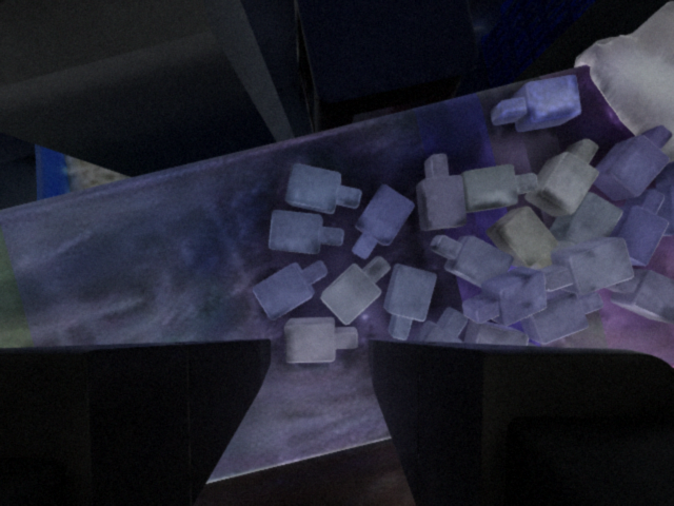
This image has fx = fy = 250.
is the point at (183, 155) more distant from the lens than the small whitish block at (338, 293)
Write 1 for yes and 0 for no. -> 1
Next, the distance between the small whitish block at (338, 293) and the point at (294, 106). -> About 98.5 cm
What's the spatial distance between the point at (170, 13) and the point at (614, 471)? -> About 19.5 cm
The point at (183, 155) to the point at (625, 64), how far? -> About 28.3 cm
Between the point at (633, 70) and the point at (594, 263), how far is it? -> About 9.0 cm
